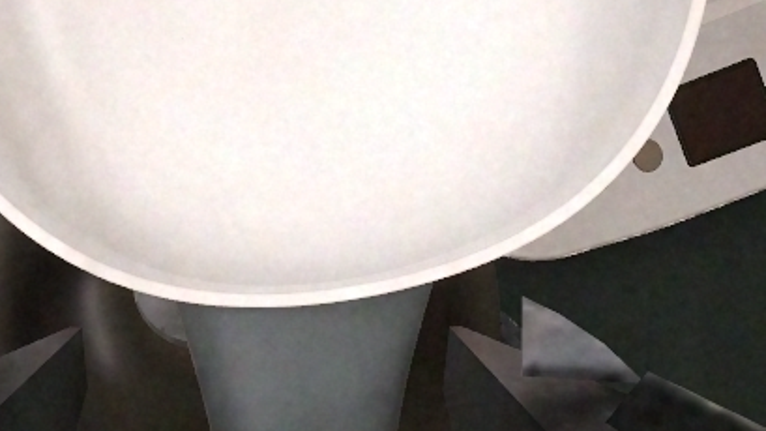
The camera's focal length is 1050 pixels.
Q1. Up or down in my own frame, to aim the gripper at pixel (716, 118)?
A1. down

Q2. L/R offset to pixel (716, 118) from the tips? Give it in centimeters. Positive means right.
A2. +10.7

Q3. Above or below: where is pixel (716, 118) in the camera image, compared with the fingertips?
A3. above

